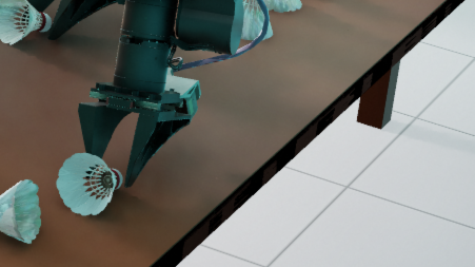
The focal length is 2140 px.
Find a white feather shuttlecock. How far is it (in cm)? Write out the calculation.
Pixel: (75, 171)
Edges: (61, 166), (110, 201)
Apparent size = √((110 - 61)² + (201 - 166)²) = 60 px
Real size ≈ 6.3 cm
Depth = focal length · real size / apparent size = 2140 · 6.3 / 60 = 224.7 cm
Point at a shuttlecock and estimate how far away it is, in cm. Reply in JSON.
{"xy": [17, 207], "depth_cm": 221.0}
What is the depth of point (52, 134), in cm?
241.7
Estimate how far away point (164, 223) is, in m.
2.254
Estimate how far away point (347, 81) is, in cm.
263.4
